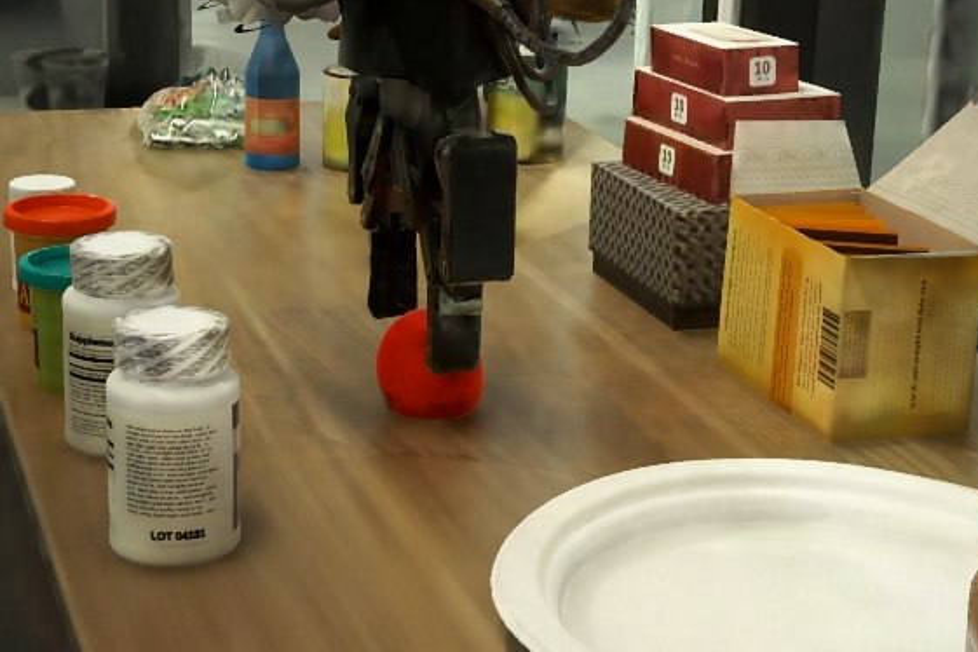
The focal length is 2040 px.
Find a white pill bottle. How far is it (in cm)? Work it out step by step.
Position in the image: (157, 434)
Endpoints: (172, 383), (175, 566)
Apparent size = sqrt((175 - 172)^2 + (566 - 383)^2) = 183 px
Actual size ≈ 6.5 cm
Depth = focal length * actual size / apparent size = 2040 * 6.5 / 183 = 72.5 cm
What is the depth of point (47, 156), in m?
1.301
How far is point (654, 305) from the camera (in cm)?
101.1
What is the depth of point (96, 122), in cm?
140.3
